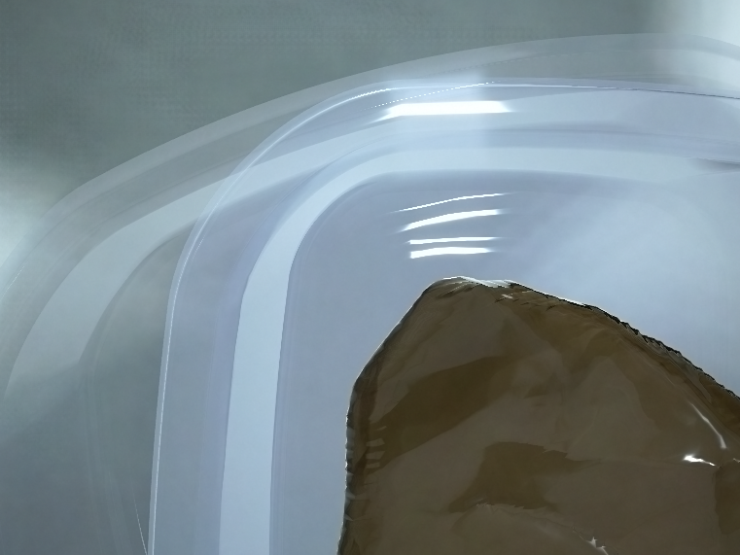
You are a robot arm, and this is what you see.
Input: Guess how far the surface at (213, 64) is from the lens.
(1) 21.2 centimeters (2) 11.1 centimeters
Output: 1
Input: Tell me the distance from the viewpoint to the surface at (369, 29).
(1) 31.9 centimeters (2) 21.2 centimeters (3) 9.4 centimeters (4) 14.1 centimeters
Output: 2
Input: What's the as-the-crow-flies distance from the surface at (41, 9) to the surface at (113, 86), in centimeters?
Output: 1.9 centimeters
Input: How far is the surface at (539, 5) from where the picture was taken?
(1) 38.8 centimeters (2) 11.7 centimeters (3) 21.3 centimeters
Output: 3
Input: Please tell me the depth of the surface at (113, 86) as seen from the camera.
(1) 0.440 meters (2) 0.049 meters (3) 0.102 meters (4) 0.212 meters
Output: 4
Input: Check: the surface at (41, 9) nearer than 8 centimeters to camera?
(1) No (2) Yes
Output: 1
